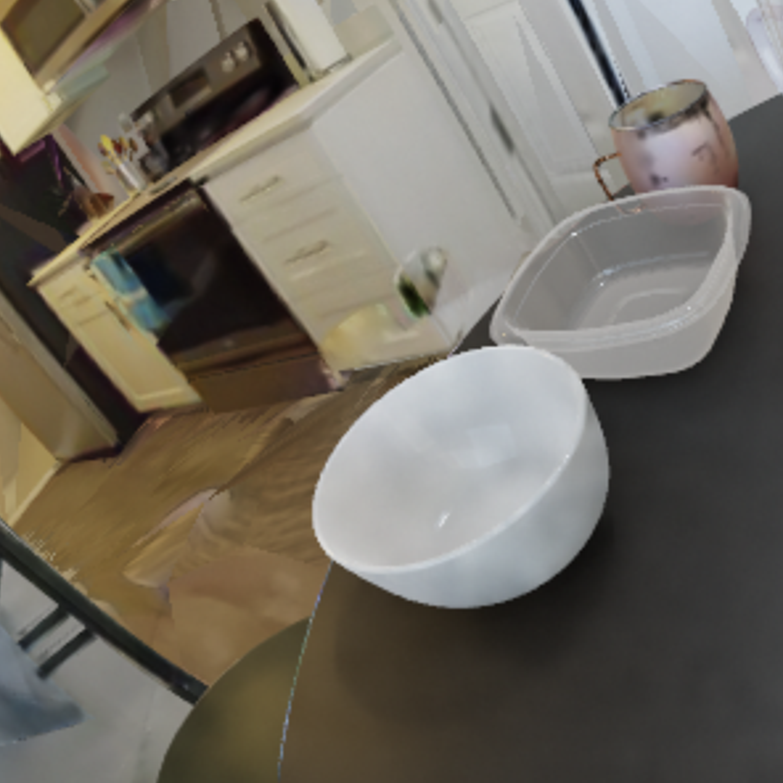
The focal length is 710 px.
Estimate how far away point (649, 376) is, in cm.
44.1
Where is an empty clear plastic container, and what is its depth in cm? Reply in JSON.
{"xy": [646, 310], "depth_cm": 49.4}
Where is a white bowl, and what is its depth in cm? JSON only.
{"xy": [485, 448], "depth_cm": 43.4}
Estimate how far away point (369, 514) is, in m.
0.40
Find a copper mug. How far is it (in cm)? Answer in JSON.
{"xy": [691, 144], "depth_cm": 49.9}
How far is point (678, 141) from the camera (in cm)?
49.9
